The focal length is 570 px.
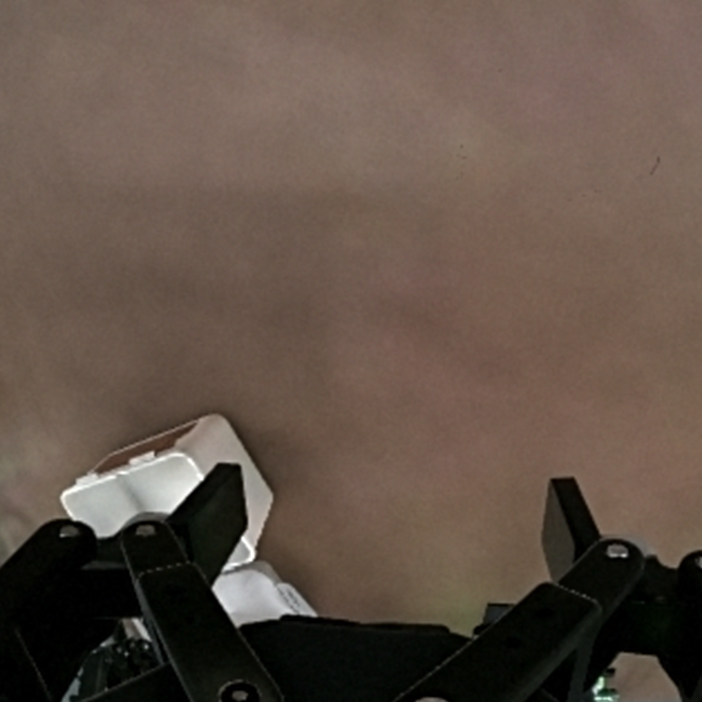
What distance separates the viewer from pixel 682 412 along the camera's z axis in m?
0.549

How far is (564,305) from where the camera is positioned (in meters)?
0.532

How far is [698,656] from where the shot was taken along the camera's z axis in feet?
0.292

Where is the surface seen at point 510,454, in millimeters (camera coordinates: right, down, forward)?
(173, 116, 601)

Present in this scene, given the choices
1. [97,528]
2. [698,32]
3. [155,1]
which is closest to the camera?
[698,32]

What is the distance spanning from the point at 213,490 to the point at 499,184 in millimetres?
444

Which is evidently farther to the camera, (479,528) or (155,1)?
(479,528)

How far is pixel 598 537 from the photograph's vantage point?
4.30 inches

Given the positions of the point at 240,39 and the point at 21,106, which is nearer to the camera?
the point at 240,39

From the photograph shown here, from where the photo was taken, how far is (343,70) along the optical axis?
1.607ft

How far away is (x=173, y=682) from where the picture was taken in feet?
0.247

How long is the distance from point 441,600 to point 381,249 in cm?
46.2

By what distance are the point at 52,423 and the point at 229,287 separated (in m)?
0.352

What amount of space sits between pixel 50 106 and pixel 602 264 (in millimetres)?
627

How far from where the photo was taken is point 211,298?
1.961 ft

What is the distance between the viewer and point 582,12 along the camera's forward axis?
0.427m

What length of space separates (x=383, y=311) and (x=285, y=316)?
103 mm

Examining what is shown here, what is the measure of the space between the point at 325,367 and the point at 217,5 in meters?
0.392

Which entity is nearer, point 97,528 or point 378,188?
point 378,188

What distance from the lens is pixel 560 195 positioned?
19.45 inches

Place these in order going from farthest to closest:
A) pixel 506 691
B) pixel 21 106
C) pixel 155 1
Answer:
pixel 21 106
pixel 155 1
pixel 506 691

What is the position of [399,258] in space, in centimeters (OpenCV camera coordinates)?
(4.6, -9.0, 54.6)

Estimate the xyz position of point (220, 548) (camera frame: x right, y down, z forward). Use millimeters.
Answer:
(-34, 51, 139)
